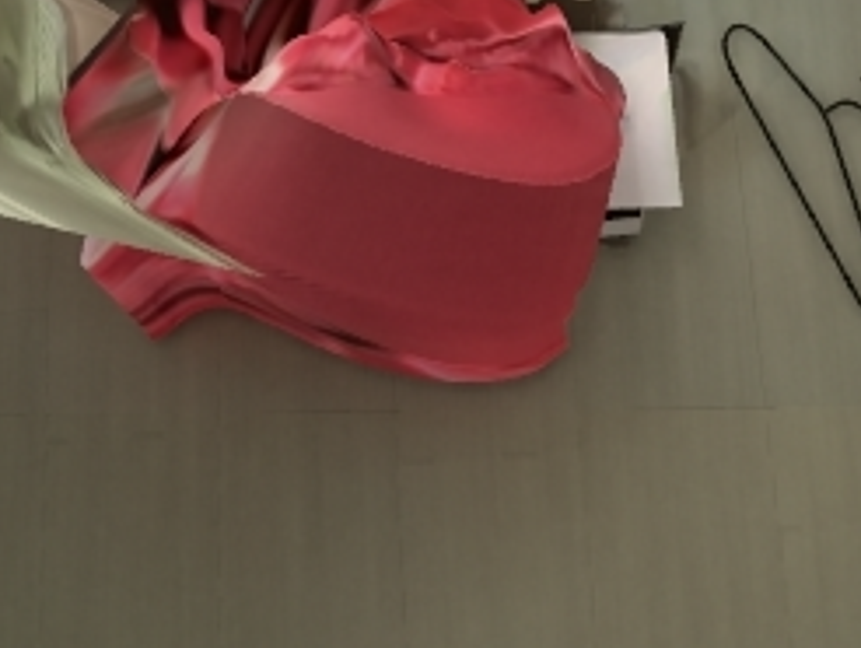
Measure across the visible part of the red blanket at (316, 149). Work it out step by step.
Real size ≈ 54.1 cm
Endpoints: (109, 28), (577, 303)
Size in the image = √((577 − 109)² + (303 − 28)²) = 543 px
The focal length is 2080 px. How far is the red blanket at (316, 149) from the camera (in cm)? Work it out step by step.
Distance from the camera = focal length × real size ÷ size in the image = 2080 × 54.1 ÷ 543 = 207.2 cm
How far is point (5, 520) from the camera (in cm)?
226.3
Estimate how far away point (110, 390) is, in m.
2.297
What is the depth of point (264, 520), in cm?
221.7
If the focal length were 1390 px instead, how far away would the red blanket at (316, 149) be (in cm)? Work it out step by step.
Distance from the camera = focal length × real size ÷ size in the image = 1390 × 54.1 ÷ 543 = 138.5 cm
